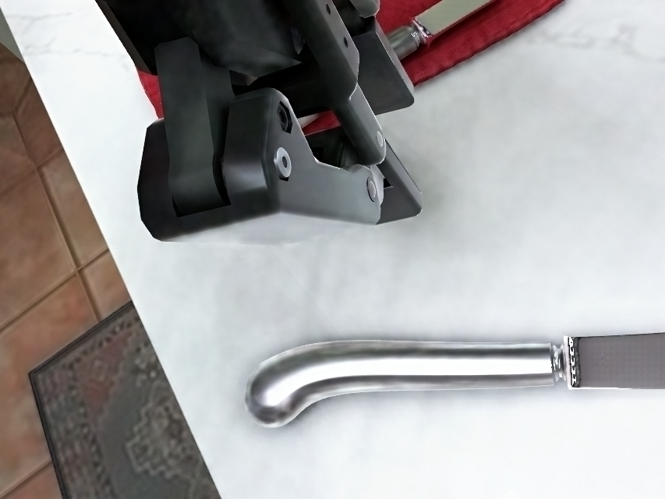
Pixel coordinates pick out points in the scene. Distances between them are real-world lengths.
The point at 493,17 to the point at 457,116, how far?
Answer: Roughly 4.8 centimeters
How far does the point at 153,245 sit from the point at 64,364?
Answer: Roughly 128.9 centimeters
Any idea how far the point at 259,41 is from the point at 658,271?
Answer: Roughly 17.0 centimeters
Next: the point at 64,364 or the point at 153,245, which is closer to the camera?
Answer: The point at 153,245
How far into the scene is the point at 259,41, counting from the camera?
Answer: Roughly 14.1 centimeters
